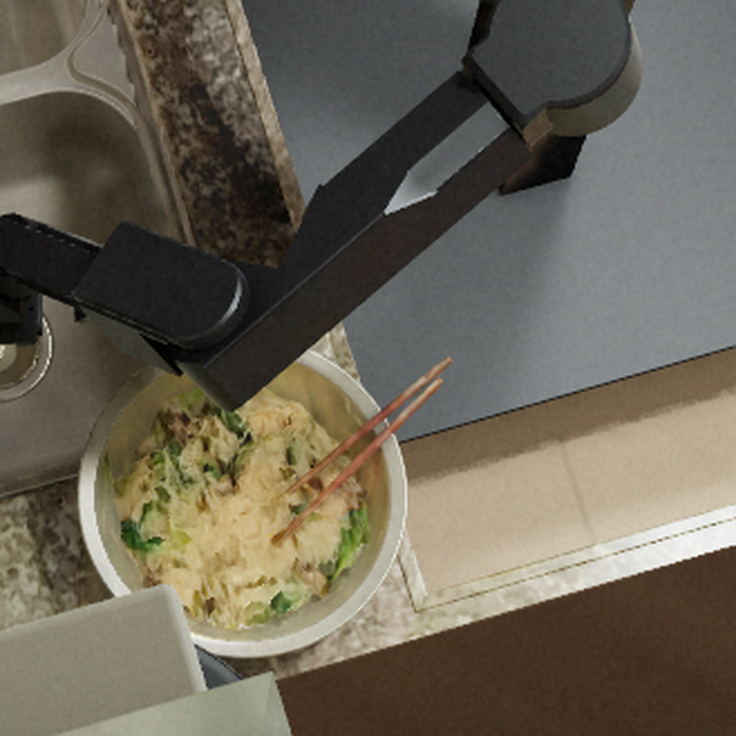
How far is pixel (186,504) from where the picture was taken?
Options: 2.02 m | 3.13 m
3.13 m

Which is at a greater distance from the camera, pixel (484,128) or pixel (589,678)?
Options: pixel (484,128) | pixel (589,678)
pixel (484,128)

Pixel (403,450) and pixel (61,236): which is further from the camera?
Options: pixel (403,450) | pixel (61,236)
pixel (403,450)

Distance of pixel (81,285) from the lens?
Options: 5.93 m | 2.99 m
2.99 m

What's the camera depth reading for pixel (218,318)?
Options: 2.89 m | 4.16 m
2.89 m

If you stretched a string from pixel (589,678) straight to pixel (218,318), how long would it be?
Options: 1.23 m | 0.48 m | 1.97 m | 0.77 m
1.23 m

